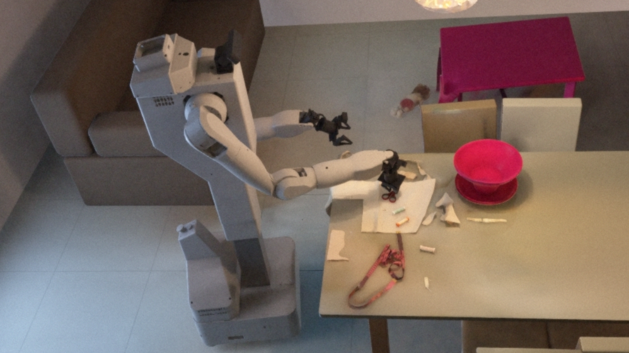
1. Please tell me the depth of pixel (528, 82) as seen from the camera.
4.01 metres
2. Please tell me the depth of the crumpled cream fabric offcut near (452, 218) as seen from the camera.
2.90 metres
3. Please tell me the depth of the magenta round container near (486, 160) as seen from the camera.
3.04 metres
4. Please tell me the depth of the pink measuring tape near (385, 260) as seen from the camera.
2.79 metres
5. Please tell me the depth of the flat beige cutout near (333, 249) as seen from the camera.
2.89 metres
